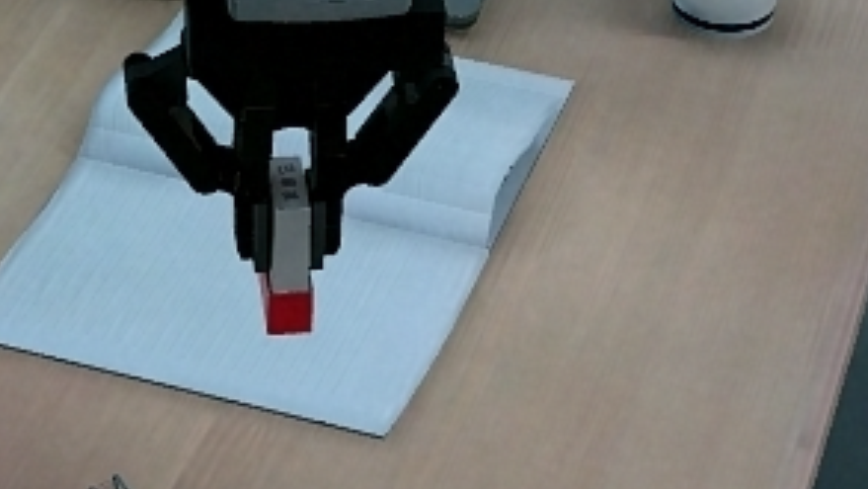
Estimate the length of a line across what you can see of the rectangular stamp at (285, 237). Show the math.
Actual span ~ 7.3 cm
Opposite edges: (285, 157), (285, 334)
Span in the image = 334 - 157 = 177 px
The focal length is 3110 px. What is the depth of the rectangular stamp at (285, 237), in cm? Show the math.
Distance from the camera = focal length * actual span / span in the image = 3110 * 7.3 / 177 = 128.3 cm
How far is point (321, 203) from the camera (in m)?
1.225
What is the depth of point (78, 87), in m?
1.599
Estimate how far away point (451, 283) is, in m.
1.475
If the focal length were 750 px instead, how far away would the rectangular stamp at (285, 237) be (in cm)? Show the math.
Distance from the camera = focal length * actual span / span in the image = 750 * 7.3 / 177 = 30.9 cm
